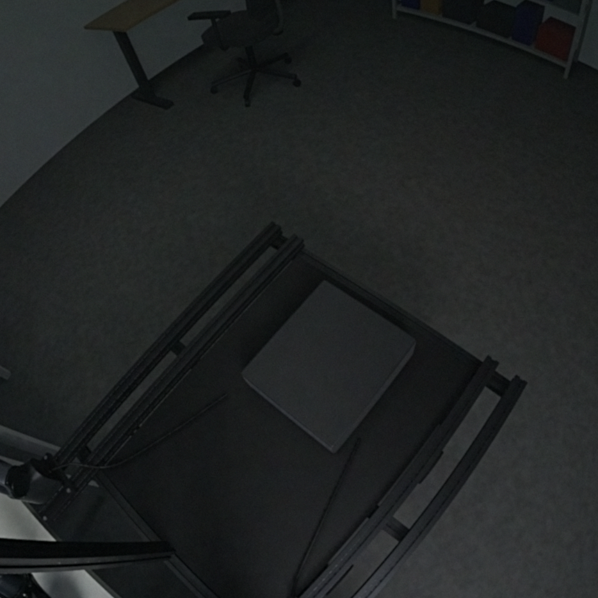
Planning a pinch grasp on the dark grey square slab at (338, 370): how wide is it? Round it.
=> roughly 24 cm
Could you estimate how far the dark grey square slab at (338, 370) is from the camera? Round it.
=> About 78 cm.
